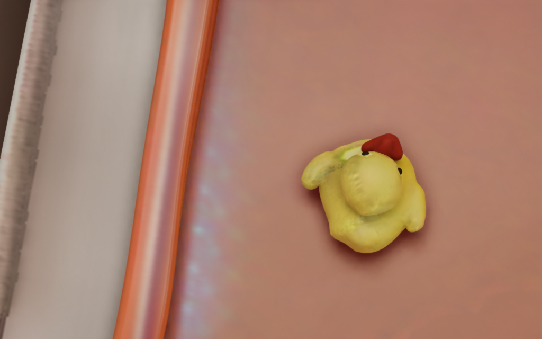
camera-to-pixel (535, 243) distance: 0.399 m
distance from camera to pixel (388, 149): 0.378 m
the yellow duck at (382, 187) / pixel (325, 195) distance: 0.024 m
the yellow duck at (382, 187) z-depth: 0.372 m
